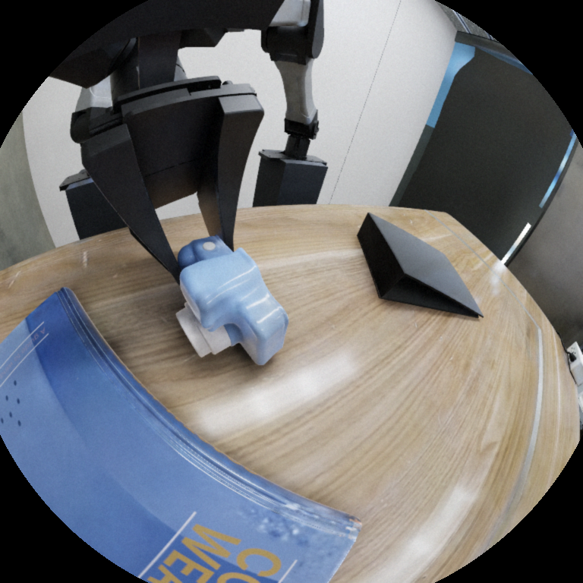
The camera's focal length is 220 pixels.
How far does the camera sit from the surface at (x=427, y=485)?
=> 9.2 cm.
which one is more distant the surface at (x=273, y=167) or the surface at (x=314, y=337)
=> The surface at (x=273, y=167).
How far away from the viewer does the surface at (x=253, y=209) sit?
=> 27.3 cm.
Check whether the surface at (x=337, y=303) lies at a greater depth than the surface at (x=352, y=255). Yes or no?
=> No.
